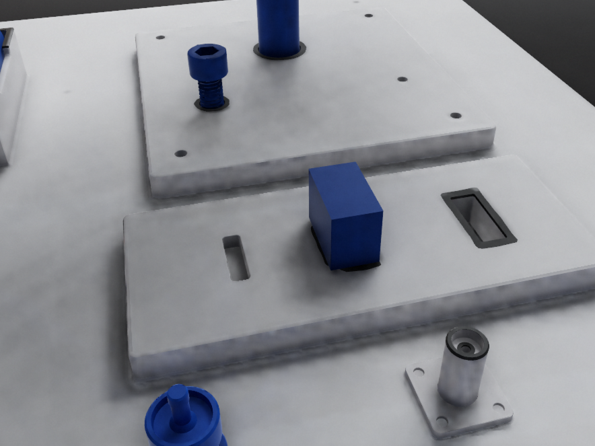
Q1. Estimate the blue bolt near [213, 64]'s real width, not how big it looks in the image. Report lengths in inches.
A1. The real width of the blue bolt near [213, 64] is roughly 0.4 inches.

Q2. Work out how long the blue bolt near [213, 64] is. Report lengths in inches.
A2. The real-world length of the blue bolt near [213, 64] comes to approximately 0.8 inches.

